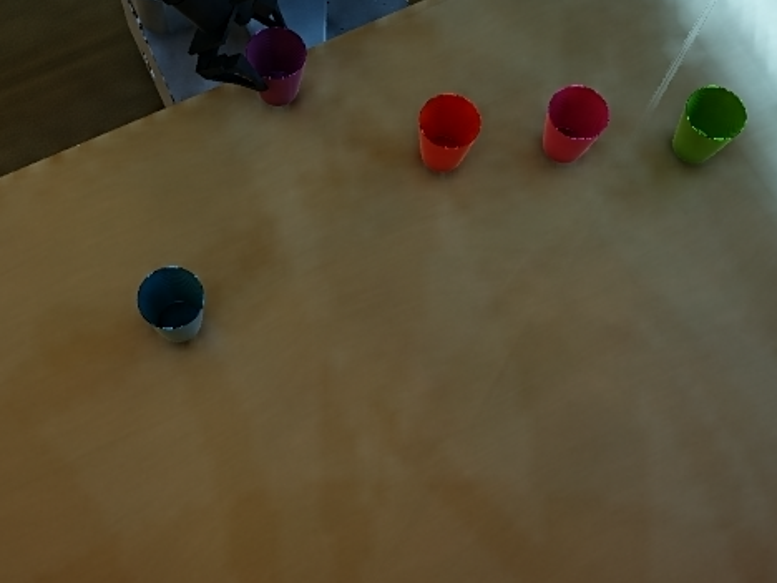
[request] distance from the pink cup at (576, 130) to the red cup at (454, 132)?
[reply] From the pink cup at (576, 130) to the red cup at (454, 132) it is 0.16 metres.
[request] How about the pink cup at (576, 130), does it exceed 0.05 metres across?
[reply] yes
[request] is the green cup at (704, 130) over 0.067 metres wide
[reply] yes
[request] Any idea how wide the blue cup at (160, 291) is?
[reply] Edge to edge, the blue cup at (160, 291) spans 0.08 metres.
